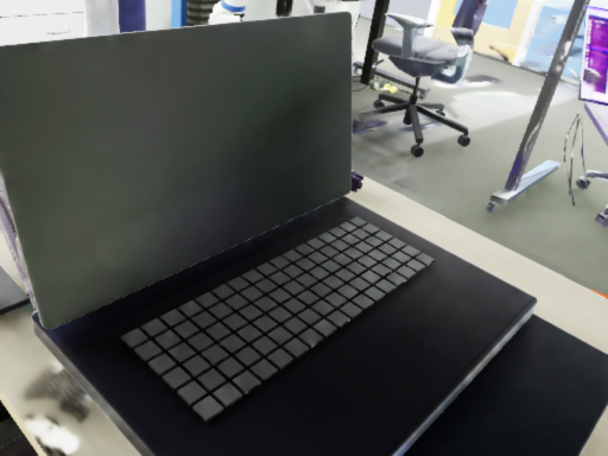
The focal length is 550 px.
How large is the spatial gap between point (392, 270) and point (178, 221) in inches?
8.97

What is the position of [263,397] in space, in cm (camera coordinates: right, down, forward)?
(-3.2, 13.1, 42.6)

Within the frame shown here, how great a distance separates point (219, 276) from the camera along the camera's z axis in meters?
0.55

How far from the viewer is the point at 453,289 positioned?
573 mm

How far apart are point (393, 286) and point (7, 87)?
0.38m

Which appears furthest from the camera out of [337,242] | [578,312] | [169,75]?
[578,312]

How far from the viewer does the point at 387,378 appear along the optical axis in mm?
458

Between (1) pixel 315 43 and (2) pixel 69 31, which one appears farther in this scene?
(2) pixel 69 31

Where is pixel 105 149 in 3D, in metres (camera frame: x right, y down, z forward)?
(-0.160, -0.063, 0.443)

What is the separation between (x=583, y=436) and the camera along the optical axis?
466 millimetres

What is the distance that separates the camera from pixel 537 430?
465mm

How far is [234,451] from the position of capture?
0.38 meters

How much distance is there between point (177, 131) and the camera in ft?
1.61

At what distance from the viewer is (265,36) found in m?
0.54

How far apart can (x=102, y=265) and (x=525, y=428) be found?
0.38m

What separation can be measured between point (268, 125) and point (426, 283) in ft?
0.76

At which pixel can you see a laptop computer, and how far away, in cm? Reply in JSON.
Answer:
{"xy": [261, 327], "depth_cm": 48.5}

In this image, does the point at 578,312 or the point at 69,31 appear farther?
the point at 69,31
